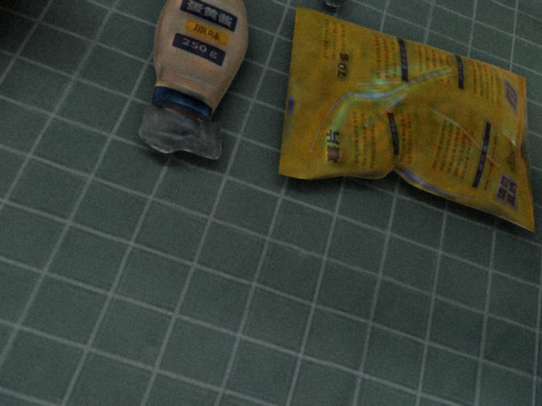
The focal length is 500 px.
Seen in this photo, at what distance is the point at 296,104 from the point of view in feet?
1.402

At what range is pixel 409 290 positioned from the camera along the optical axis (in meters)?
0.414

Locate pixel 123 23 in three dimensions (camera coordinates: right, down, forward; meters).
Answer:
(-0.131, -0.160, 0.448)

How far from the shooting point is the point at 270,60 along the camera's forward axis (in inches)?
18.43

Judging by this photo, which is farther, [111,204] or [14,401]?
[111,204]

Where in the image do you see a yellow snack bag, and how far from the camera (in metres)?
(459, 144), 0.425 metres

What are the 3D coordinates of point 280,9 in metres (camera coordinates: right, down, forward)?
(0.009, -0.189, 0.493)

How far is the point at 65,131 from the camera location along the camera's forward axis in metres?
0.400

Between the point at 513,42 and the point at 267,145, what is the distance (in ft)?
1.030

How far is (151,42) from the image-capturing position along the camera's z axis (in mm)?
447

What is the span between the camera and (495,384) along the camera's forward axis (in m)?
0.401

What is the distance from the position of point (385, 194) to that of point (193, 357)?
213 millimetres

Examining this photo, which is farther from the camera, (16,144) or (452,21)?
(452,21)

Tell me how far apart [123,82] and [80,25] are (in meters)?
0.068

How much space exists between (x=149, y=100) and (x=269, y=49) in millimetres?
125

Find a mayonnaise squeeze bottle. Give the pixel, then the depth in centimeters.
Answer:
(198,36), 41.0 centimeters

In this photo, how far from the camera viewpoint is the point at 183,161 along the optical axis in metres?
0.412

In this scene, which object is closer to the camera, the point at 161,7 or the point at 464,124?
the point at 464,124

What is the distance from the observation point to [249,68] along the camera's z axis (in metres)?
0.460
